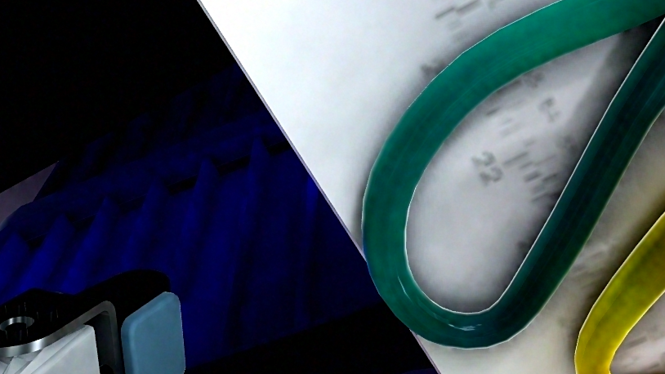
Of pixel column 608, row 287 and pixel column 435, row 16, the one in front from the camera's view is pixel column 435, row 16.
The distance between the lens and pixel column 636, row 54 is 18 centimetres.
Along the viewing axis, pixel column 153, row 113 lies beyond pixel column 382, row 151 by 67 centimetres.
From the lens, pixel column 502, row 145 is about 19 centimetres away.
